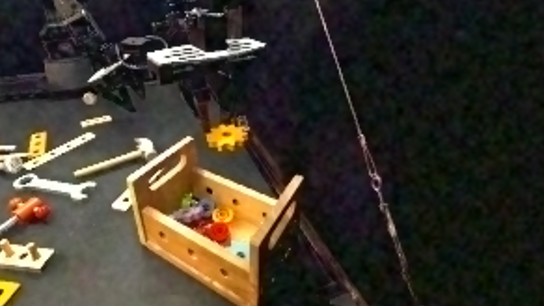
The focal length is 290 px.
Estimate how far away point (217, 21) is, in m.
0.338
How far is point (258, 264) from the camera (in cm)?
31.2
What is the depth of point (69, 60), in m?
0.910
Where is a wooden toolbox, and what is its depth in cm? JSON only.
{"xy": [226, 267], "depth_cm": 35.7}
